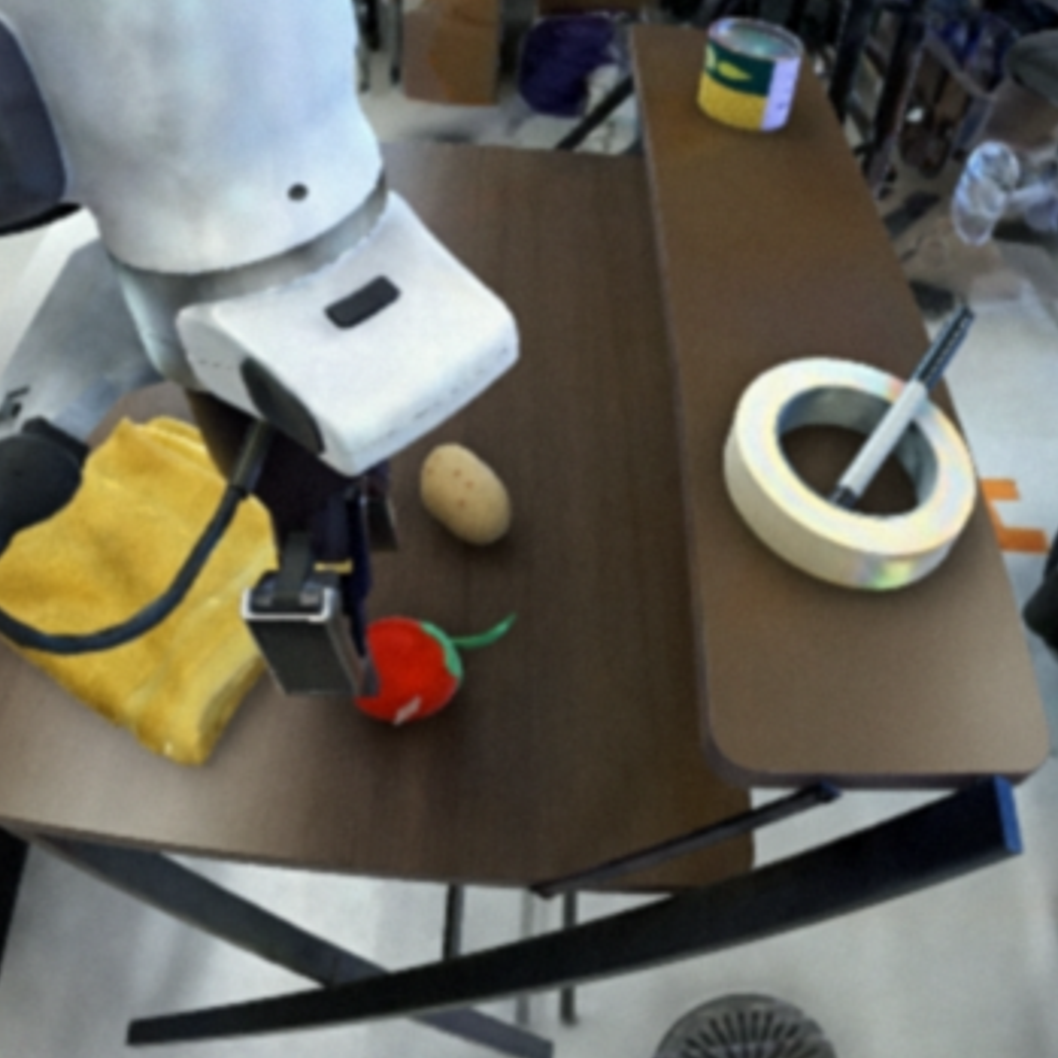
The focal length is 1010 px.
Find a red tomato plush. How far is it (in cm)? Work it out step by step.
Pixel: (419, 659)
Endpoints: (432, 624), (436, 712)
Size in pixels = √((436 - 432)² + (712 - 624)²) = 88 px
Real size ≈ 4.3 cm
Distance = focal length × real size / size in pixels = 1010 × 4.3 / 88 = 49.4 cm
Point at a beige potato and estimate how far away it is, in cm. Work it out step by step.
Pixel: (471, 495)
Endpoints: (427, 459), (502, 534)
Size in pixels = √((502 - 427)² + (534 - 459)²) = 106 px
Real size ≈ 6.1 cm
Distance = focal length × real size / size in pixels = 1010 × 6.1 / 106 = 58.1 cm
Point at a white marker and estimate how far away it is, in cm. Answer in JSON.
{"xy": [889, 425], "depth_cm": 41.4}
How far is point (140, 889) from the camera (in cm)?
54.2
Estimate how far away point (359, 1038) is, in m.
1.008
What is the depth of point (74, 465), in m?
0.293
